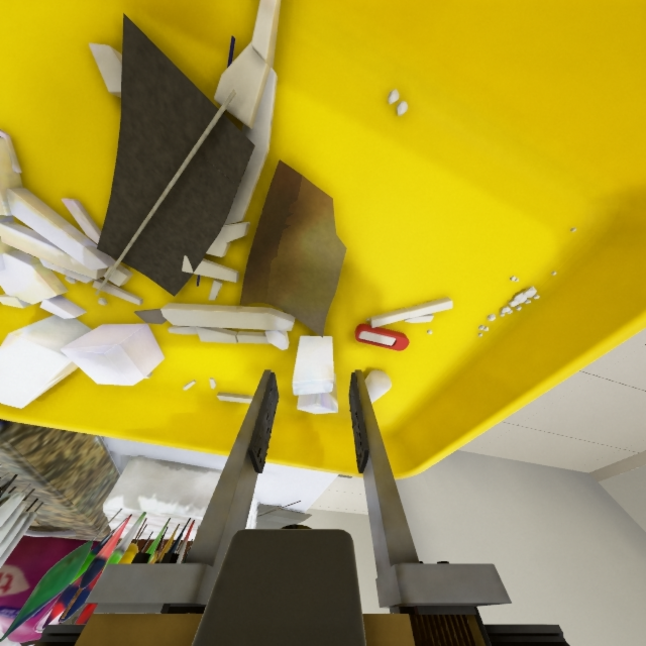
### Distance of the foam block at x=123, y=363 relative to the foam strip at x=385, y=319, in centimeters? Format: JSON
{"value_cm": 16.9}

### Judging from the image, how far is point x=635, y=150 from point x=382, y=95, in centimeters? Format: JSON
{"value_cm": 9.7}

### Given the thin rod at x=117, y=262 and the green leaf-shaped blade at x=62, y=569, return the one farther from the camera. Format: JSON
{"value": "green leaf-shaped blade"}

### Work out how far the foam block at x=123, y=363 is from the camera's viewpoint. (in centimeters) Format: JSON
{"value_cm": 12.4}

### I'm wondering how far the green leaf-shaped blade at x=62, y=569 is from the thin rod at x=117, y=262. (in centimeters) Format: JSON
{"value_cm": 28.7}

